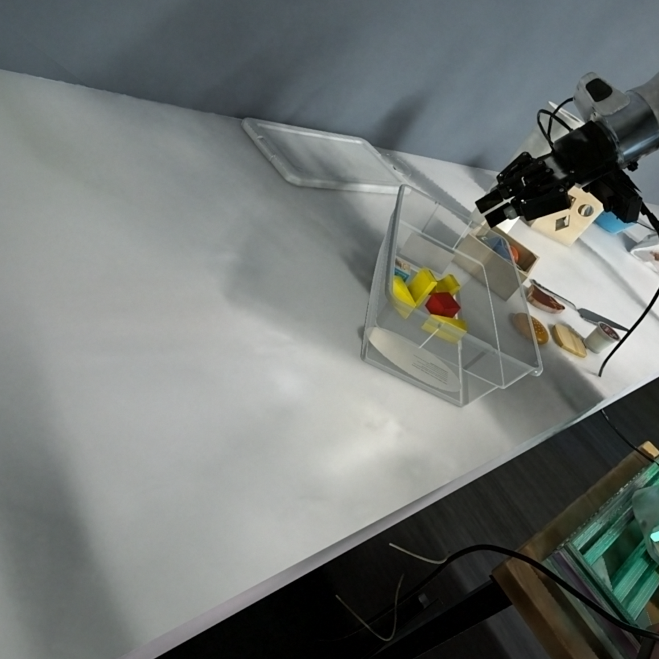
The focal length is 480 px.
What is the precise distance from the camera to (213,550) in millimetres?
355

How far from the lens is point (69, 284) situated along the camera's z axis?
0.468 metres

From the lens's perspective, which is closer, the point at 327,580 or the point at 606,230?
the point at 327,580

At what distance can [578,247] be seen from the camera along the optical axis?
1331 mm

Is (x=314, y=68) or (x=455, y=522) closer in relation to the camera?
(x=314, y=68)

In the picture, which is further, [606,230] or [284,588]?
[606,230]

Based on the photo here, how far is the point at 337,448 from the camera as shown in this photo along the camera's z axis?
0.470 meters

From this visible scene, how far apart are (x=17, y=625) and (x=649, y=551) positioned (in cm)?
77.9

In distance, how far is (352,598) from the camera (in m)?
1.465

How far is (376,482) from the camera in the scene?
0.461 m

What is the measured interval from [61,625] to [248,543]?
128 mm

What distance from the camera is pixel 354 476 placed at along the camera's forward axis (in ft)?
1.495

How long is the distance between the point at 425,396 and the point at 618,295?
0.878m

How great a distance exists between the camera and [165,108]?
2.681ft

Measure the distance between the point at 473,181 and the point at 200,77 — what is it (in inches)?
31.48

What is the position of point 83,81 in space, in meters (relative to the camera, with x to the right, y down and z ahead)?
(-0.378, -0.380, 0.741)

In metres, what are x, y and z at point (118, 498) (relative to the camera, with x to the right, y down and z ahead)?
(-0.154, 0.124, 0.352)
